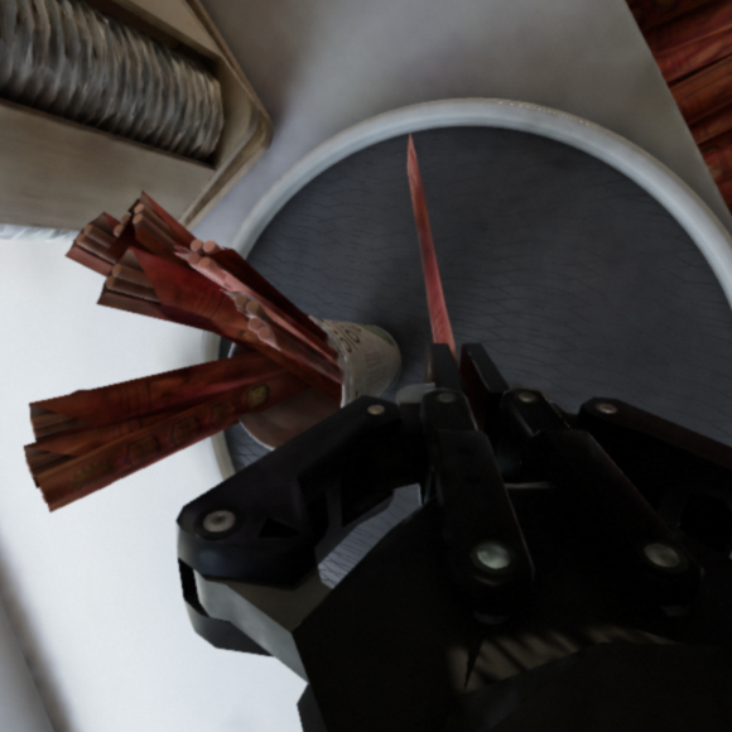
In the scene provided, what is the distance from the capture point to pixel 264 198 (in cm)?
41.7

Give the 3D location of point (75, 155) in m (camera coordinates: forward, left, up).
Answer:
(0.344, 0.198, 0.143)

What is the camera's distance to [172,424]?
0.281 meters

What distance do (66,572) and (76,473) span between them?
0.557 m

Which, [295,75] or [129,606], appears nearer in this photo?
[295,75]

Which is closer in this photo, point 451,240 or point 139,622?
point 451,240

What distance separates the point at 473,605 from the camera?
0.069 meters

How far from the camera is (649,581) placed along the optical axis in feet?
0.228

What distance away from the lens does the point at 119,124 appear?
0.360 m

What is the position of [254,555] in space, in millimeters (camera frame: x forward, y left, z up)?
(79, 18, -30)

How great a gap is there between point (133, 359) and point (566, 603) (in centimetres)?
57.6

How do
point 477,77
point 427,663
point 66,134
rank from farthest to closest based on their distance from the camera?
point 477,77 → point 66,134 → point 427,663

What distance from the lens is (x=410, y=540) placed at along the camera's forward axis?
85 millimetres

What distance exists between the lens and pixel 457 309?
0.371m

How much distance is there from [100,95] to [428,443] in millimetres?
352

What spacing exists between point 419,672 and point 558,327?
1.027 feet

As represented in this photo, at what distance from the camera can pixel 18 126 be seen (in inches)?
11.95
